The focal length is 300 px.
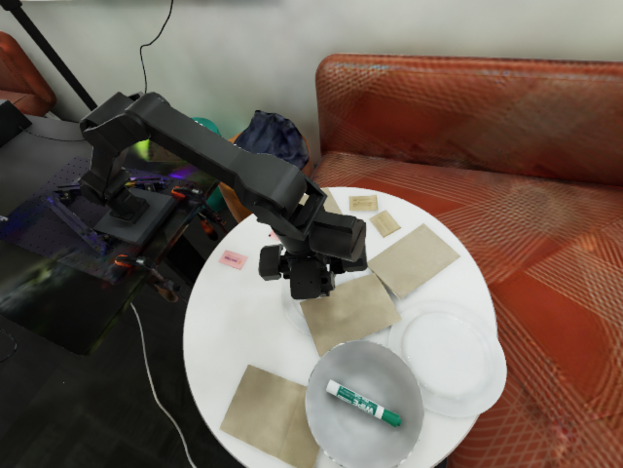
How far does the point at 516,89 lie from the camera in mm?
867

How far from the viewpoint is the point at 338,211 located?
0.723m

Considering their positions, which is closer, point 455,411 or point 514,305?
point 455,411

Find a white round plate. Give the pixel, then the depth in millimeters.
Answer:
(437, 331), 526 millimeters

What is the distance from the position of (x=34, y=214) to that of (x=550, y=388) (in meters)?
1.350

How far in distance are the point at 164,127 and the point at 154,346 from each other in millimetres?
1285

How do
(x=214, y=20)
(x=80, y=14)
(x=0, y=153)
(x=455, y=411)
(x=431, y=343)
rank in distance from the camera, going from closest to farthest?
(x=455, y=411) < (x=431, y=343) < (x=0, y=153) < (x=214, y=20) < (x=80, y=14)

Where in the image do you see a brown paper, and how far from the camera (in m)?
(416,270), 0.607 m

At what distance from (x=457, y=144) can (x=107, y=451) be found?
1.706 meters

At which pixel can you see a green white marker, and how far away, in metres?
(367, 404), 0.464 metres

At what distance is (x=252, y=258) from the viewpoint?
0.681 m

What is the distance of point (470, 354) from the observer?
1.633 ft

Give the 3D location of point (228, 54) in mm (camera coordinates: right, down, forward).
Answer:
(-377, -815, 1358)

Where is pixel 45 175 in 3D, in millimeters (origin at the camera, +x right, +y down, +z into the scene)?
(-806, -175, 907)

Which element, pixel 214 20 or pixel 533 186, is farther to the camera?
pixel 214 20

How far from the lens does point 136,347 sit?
1348 millimetres

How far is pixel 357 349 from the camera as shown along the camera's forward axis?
503 mm

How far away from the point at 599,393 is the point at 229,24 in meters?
1.671

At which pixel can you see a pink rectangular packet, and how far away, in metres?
(233, 259), 0.684 metres

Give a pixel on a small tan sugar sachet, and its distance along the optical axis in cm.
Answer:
[381, 222], 68.3 cm

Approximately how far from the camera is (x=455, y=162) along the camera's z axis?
1095 mm

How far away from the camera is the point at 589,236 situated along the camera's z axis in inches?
34.17
